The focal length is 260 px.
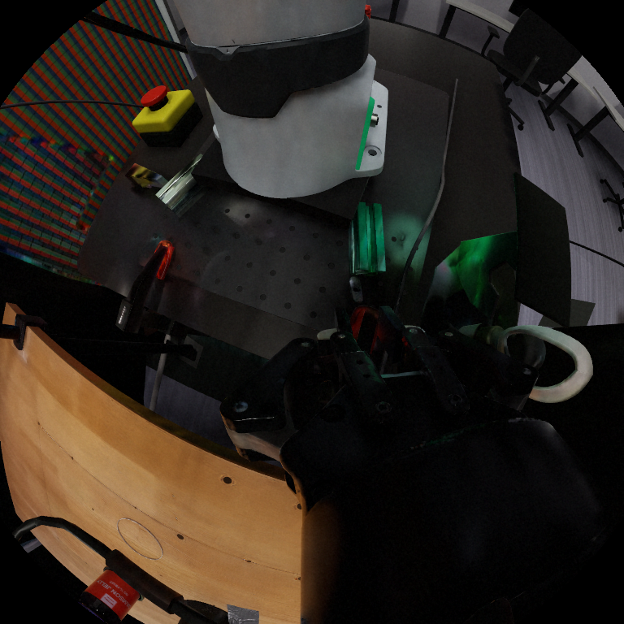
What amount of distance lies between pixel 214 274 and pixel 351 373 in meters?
0.203

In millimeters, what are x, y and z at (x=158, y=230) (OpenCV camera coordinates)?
(-182, -97, 256)

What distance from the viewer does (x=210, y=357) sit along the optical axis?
1.082m

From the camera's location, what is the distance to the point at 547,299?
0.099 metres

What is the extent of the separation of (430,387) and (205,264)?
23.9 centimetres

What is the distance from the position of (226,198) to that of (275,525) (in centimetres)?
36.5

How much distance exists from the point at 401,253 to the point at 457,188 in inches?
5.65

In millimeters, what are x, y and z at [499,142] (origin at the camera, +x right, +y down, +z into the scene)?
(322, -291, 290)

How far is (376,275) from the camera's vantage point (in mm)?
239

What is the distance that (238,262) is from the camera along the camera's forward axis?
249mm

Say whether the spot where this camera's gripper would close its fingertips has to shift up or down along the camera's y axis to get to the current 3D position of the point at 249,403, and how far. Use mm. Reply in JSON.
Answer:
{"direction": "down", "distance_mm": 26}

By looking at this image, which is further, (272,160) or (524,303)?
(272,160)

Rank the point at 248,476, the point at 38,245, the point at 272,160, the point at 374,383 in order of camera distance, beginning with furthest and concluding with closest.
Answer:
the point at 38,245, the point at 248,476, the point at 272,160, the point at 374,383

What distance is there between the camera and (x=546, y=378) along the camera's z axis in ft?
1.509

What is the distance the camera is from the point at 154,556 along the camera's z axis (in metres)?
0.194

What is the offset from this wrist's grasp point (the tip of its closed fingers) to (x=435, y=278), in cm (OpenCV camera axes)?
(10.0, -4.2, 8.2)

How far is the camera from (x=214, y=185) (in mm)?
230

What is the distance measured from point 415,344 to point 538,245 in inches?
3.80

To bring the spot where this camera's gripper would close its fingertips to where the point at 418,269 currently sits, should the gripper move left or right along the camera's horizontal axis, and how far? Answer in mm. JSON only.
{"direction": "right", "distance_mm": 77}

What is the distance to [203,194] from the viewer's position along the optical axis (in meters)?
0.259

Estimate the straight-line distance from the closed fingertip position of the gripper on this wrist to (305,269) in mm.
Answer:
98

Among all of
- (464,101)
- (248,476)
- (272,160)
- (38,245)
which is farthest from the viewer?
(38,245)

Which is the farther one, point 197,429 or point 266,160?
point 197,429

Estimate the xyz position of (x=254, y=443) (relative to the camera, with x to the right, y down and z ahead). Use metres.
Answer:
(-0.020, 0.045, 0.080)

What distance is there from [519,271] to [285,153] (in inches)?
6.70

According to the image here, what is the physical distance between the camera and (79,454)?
0.214 meters

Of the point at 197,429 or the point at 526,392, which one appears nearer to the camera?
the point at 526,392
